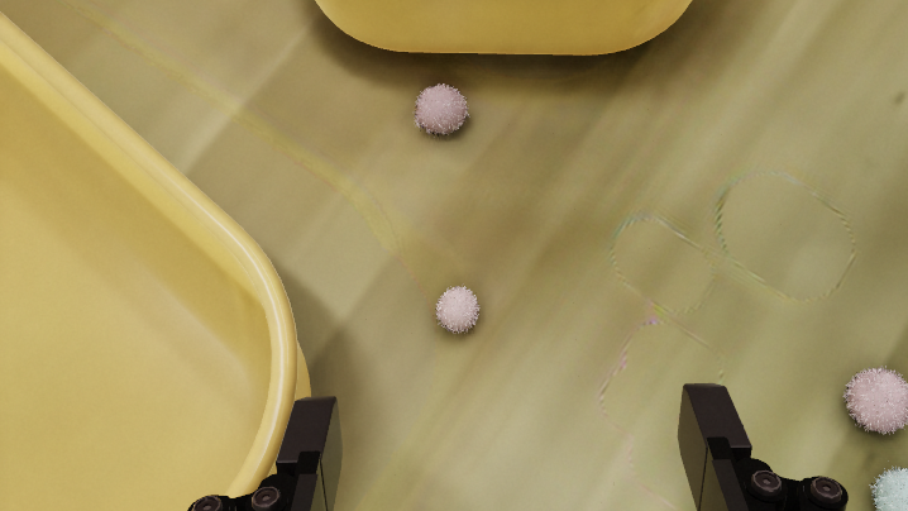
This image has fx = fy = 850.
The move that takes the tool tip to the point at [613, 65], in its own frame, is 4.3 cm to the right, 2.5 cm up and 15.1 cm forward.
From the lens, the small pink pom pom at [433, 109] is about 28.4 cm away.
From the hand camera's perspective, the small pink pom pom at [433, 109] is offset from the gripper centerline by 1.7 cm up.
